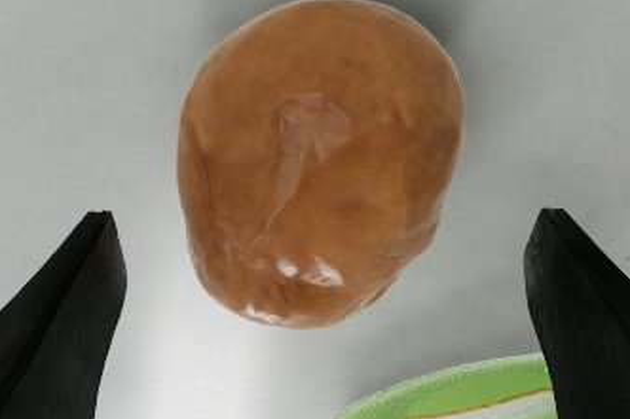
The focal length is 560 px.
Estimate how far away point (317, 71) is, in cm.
9.7
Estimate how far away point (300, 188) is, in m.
0.10
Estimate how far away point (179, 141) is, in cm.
12.3
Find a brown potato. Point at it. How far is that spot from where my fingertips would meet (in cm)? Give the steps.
Where the fingertips would meet: at (324, 243), depth ≈ 13.2 cm
Brown potato: at (363, 107), depth ≈ 9.6 cm
Ahead = object depth − fingertip depth = 9.6 − 13.2 = -3.6 cm
Right of the fingertips ≈ 0.5 cm
Down from the fingertips ≈ -3.0 cm
Distance = √(ahead² + right² + down²) = √((-3.6)² + 0.5² + (-3.0)²) = 4.7 cm
